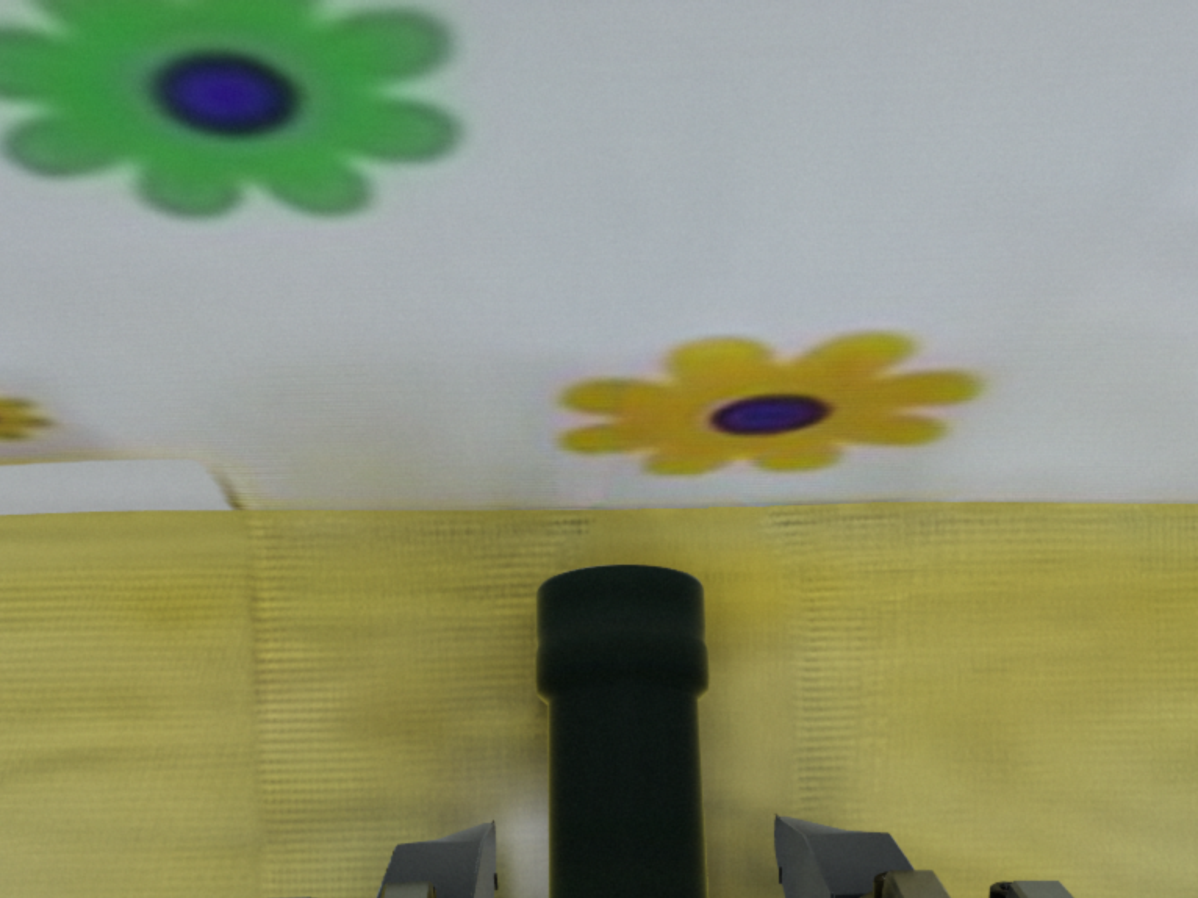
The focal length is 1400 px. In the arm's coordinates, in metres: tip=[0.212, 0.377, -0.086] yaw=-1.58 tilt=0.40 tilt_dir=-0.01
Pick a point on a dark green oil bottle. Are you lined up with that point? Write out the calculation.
Dark green oil bottle: at (624, 634)
Going straight down, the gripper lands at: (630, 839)
Offset right in the picture: about 0.001 m
Offset up in the picture: about 0.036 m
Picture right, in the arm's axes = (cos(yaw), sin(yaw)) = (cos(-1.58), sin(-1.58)) = (-0.009, -1.000)
Picture up, in the arm's axes = (-sin(yaw), cos(yaw)) = (1.000, -0.009)
Move = offset right * picture right + offset up * picture up = 0.001 * (-0.009, -1.000) + 0.036 * (1.000, -0.009) = (0.036, -0.001) m
Target = tip + move = (0.212, 0.377) + (0.036, -0.001) = (0.248, 0.376) m
Distance to move = sqrt(0.036^2 + (-0.001)^2) = 0.036 m
Lined up (within 0.02 m)? 0.036 >= 0.02, so no
